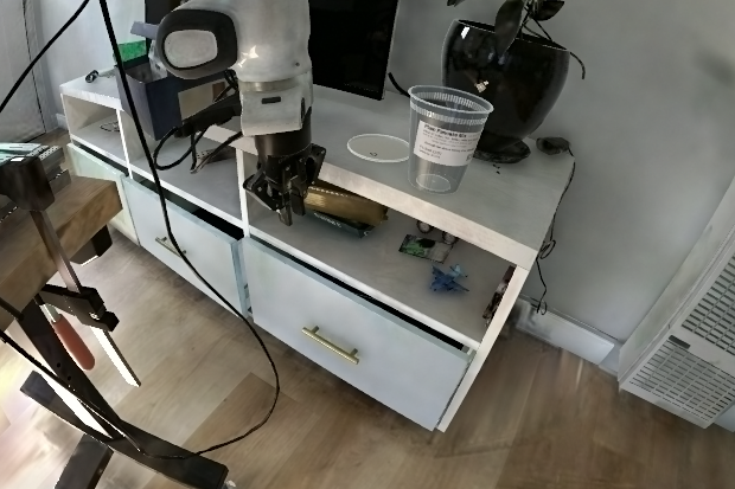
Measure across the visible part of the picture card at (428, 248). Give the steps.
Physical span ≈ 9.5 cm
Endpoints: (403, 242), (448, 254)
Apparent span = √((448 - 403)² + (254 - 242)²) = 47 px
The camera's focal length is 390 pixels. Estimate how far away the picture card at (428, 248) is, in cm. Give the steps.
Depth = focal length × physical span / apparent span = 390 × 9.5 / 47 = 78.8 cm
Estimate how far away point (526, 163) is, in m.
0.688
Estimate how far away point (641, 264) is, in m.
0.908
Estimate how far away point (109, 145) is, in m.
1.022
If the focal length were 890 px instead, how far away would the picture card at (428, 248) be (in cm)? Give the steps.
Depth = focal length × physical span / apparent span = 890 × 9.5 / 47 = 179.9 cm
